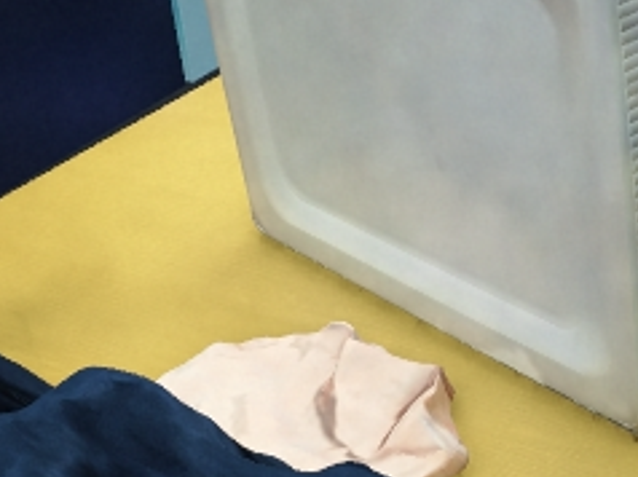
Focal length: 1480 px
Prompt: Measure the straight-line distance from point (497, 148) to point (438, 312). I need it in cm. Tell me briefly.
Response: Roughly 13.4 cm.

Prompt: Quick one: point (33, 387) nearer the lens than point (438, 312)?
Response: Yep.

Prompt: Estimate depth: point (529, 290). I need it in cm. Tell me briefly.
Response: 78.0 cm or so.

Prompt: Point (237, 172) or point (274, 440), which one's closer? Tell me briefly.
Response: Looks like point (274, 440).

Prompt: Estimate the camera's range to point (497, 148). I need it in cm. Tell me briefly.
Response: Roughly 75.7 cm.

